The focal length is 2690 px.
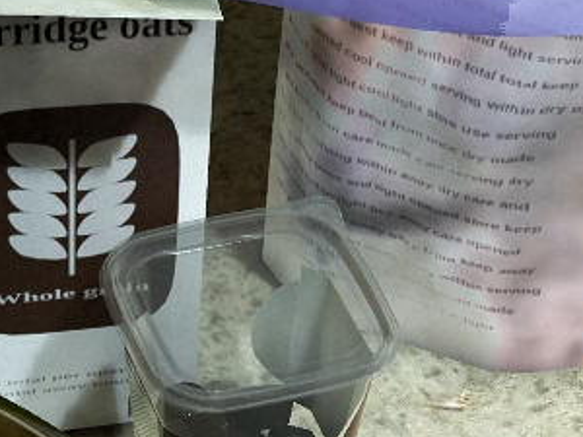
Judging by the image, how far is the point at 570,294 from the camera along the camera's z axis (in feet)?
4.280

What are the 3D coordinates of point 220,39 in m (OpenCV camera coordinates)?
(-0.040, -0.102, 1.540)

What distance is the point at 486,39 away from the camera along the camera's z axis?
122.4 cm

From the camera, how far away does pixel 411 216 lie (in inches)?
50.76

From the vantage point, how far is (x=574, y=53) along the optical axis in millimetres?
1209

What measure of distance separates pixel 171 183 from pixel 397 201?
0.449 ft

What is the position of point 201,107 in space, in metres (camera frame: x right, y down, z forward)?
(-0.039, -0.048, 1.171)

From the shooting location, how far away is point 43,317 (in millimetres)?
1238

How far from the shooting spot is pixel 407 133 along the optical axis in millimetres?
1261

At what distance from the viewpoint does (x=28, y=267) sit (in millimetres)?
1217

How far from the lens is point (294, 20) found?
4.230ft

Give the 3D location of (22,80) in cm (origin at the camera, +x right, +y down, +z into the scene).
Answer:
(-11.4, -5.8, 114.9)

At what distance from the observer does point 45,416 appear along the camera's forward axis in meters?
1.278

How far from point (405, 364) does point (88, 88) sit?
0.265 metres
